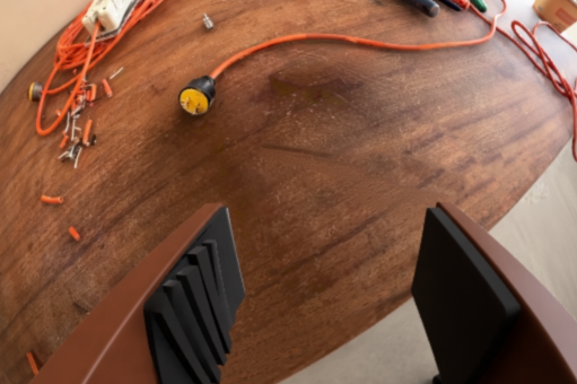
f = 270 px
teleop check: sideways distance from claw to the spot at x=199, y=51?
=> 16.7cm to the left.
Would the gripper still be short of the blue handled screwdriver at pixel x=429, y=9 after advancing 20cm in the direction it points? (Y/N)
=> Y.
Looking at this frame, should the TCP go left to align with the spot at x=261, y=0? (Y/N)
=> Y.
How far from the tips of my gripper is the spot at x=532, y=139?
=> 39.7cm.
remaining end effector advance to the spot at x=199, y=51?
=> 29.4cm.
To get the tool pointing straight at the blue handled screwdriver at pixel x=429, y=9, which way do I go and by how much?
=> 15.5cm to the right / 19.5cm up.
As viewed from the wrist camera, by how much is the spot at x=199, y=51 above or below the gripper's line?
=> 11.5cm up.
